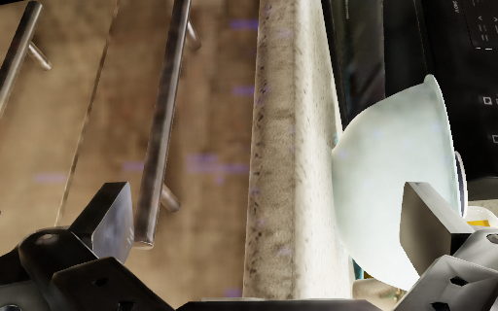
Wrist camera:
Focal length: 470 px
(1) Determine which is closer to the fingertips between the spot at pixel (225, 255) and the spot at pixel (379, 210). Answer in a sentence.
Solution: It's the spot at pixel (225, 255).
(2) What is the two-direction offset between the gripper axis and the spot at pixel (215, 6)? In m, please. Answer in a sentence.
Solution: The in-plane displacement from the gripper axis to the spot at pixel (215, 6) amounts to 0.032 m left and 0.062 m up.
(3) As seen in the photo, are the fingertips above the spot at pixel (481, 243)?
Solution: Yes.
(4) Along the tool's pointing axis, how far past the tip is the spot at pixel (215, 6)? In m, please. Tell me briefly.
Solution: 0.239 m ahead.
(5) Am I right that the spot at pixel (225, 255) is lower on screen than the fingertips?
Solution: Yes.
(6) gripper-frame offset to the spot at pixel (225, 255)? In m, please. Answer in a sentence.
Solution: The gripper should go 0.019 m left, 0.069 m down and 0.080 m forward.
